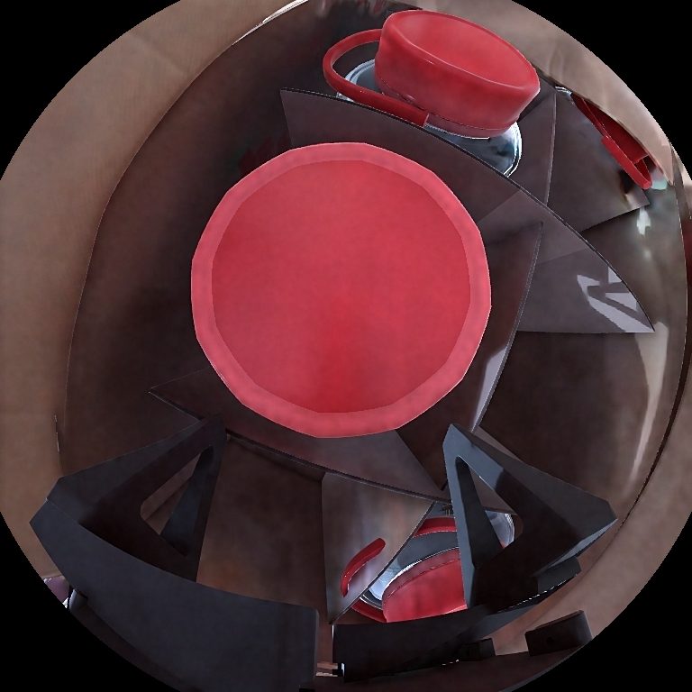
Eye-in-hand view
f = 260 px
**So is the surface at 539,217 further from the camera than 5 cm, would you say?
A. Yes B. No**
A

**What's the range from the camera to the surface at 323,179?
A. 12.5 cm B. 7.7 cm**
B

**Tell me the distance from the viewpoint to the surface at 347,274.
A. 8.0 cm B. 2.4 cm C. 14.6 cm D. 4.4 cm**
A

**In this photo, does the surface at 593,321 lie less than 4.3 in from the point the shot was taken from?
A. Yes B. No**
B

